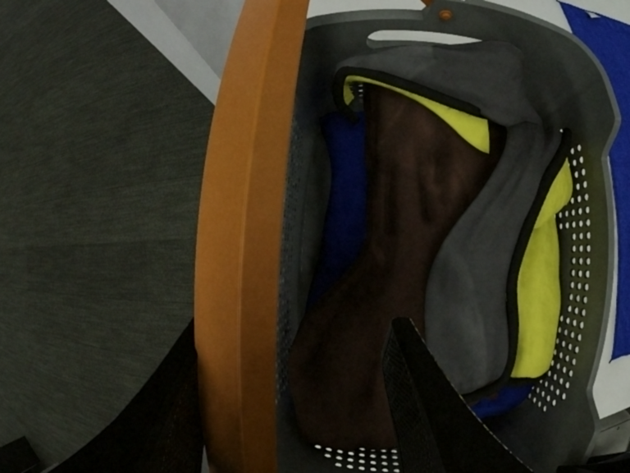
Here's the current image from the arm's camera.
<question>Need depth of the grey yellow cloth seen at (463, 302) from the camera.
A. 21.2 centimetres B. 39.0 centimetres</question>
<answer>A. 21.2 centimetres</answer>
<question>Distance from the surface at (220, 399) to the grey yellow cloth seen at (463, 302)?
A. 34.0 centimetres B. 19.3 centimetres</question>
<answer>B. 19.3 centimetres</answer>
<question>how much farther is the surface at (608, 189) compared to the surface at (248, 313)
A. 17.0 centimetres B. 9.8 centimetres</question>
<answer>B. 9.8 centimetres</answer>
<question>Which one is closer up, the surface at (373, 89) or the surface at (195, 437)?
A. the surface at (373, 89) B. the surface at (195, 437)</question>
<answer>B. the surface at (195, 437)</answer>
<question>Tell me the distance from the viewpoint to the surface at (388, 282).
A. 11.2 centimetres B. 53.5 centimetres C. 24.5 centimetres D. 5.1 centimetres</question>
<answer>C. 24.5 centimetres</answer>
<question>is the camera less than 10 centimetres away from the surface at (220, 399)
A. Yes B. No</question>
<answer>A. Yes</answer>
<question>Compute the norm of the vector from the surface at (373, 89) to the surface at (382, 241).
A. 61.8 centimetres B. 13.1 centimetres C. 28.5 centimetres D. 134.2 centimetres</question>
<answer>B. 13.1 centimetres</answer>
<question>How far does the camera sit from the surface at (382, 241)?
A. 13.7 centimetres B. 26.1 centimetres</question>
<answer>B. 26.1 centimetres</answer>
